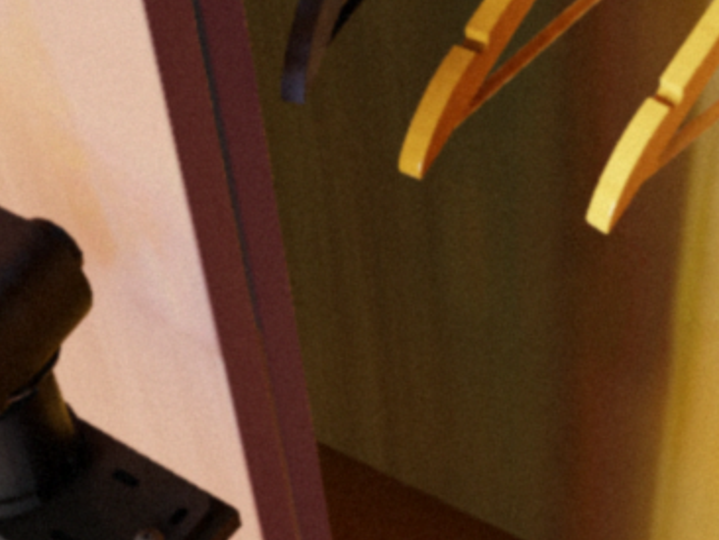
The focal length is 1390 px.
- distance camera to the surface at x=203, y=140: 72.0 cm
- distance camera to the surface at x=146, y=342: 86.3 cm
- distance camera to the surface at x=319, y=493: 100.0 cm
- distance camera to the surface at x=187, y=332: 82.1 cm
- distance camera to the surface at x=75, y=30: 69.3 cm
